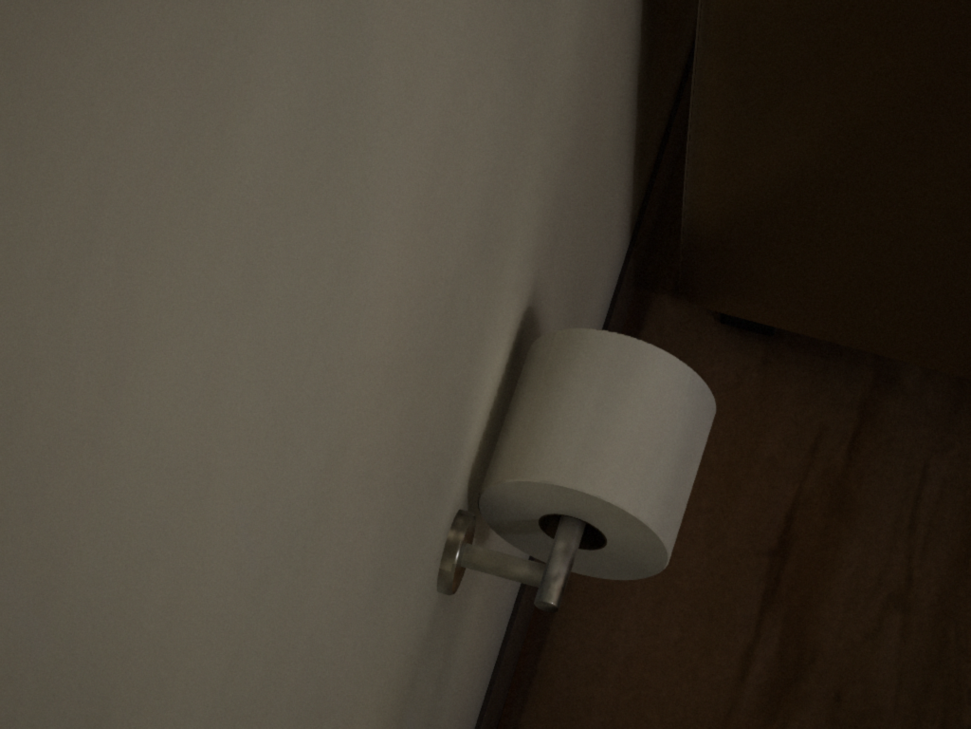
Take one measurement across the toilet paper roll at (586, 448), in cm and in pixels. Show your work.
True size ≈ 11.6 cm
Opposite edges: (504, 421), (693, 484)
Size in the image = √((693 - 504)² + (484 - 421)²) = 199 px
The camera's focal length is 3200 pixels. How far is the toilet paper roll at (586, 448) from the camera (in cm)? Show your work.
Depth = focal length × true size / size in the image = 3200 × 11.6 / 199 = 186.5 cm
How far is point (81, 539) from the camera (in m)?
1.021
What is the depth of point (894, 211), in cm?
215.4
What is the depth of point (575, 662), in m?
2.332
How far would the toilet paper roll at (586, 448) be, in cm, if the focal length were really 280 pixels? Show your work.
Depth = focal length × true size / size in the image = 280 × 11.6 / 199 = 16.3 cm
